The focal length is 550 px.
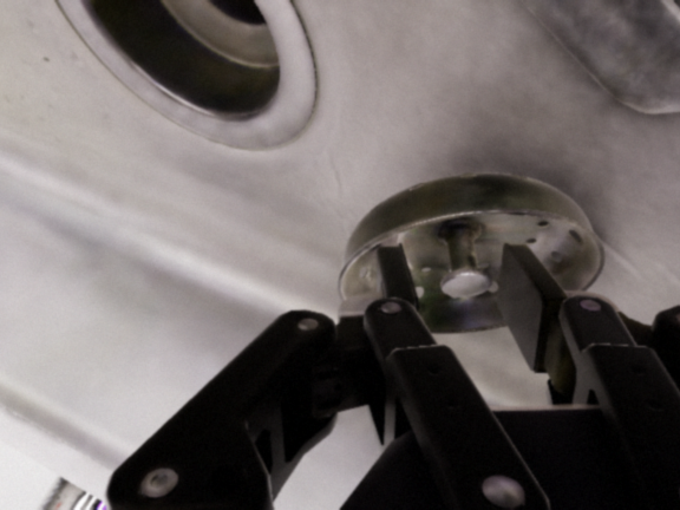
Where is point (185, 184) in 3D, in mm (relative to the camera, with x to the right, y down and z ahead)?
(-76, -35, 273)

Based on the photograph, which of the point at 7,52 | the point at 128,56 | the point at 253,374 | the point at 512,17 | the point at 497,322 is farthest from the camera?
the point at 7,52

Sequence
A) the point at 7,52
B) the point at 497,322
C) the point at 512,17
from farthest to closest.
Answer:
the point at 7,52
the point at 497,322
the point at 512,17

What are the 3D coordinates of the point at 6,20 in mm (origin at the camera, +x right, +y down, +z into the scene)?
(-142, -100, 235)

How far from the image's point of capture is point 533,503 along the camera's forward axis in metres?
0.07

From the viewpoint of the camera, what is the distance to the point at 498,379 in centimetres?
25.4

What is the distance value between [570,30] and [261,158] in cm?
14.7

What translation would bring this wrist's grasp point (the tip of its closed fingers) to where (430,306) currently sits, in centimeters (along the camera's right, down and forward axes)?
(-0.1, 1.3, 3.5)

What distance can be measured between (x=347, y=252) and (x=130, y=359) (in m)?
0.16

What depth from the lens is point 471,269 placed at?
0.16 meters

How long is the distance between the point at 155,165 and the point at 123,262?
0.06 metres

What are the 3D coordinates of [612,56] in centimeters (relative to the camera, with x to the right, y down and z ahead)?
(5.9, -4.3, 12.0)

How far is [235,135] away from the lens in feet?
0.78

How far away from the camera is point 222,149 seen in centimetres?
25.0

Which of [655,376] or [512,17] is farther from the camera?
[512,17]

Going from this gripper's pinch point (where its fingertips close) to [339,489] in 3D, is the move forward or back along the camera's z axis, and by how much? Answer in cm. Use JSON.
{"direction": "forward", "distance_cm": 6.7}

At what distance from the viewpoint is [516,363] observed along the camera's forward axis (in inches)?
9.79

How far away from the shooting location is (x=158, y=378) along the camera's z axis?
26.2cm

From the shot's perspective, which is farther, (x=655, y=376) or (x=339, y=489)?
(x=339, y=489)

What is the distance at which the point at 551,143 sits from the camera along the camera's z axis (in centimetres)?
15.3

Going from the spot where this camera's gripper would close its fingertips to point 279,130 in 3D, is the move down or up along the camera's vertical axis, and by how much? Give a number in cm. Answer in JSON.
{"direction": "up", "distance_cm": 5.5}

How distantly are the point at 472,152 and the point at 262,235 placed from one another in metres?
0.13

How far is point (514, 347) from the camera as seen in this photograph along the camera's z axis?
245 millimetres

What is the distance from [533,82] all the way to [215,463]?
11.6 cm

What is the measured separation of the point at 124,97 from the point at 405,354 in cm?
20.6

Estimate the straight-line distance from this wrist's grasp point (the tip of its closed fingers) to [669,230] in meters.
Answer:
0.06
